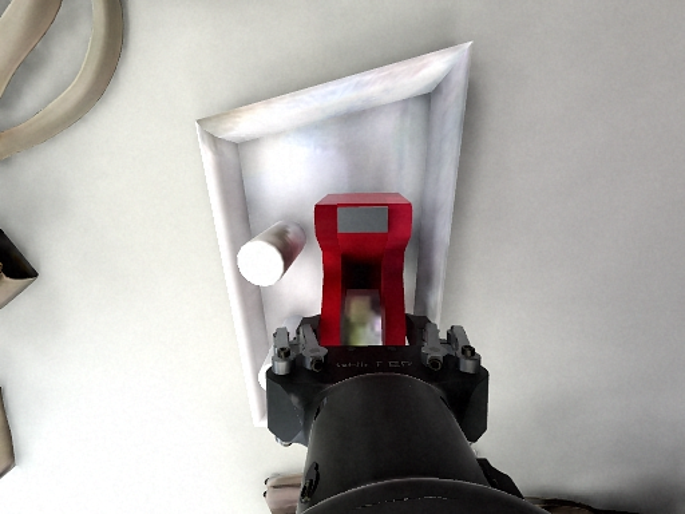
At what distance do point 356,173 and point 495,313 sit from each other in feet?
0.656

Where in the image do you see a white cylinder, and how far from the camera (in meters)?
(286, 237), 0.218 meters

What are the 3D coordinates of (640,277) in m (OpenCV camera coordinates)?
(0.279, 0.019, 0.256)

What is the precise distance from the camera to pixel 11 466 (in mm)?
426

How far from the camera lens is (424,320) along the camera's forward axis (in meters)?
0.183

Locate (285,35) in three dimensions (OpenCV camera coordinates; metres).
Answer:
(-0.045, -0.176, 0.217)

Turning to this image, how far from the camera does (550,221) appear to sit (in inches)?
9.70

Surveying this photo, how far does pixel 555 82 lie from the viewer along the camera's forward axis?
0.212 meters

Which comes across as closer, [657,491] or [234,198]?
[234,198]

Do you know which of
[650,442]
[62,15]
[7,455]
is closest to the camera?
[62,15]

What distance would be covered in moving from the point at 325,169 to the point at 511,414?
0.347 metres

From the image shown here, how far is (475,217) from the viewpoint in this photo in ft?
0.823

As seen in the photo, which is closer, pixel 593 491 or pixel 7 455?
pixel 593 491

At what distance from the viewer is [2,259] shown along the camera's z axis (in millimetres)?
307

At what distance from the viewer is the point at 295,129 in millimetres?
236

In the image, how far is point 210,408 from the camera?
359 millimetres

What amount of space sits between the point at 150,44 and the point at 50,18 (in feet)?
0.198

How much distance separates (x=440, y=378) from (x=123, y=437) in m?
0.498

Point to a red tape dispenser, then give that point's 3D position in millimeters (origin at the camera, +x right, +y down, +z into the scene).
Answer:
(371, 296), at (20, 28, 194)
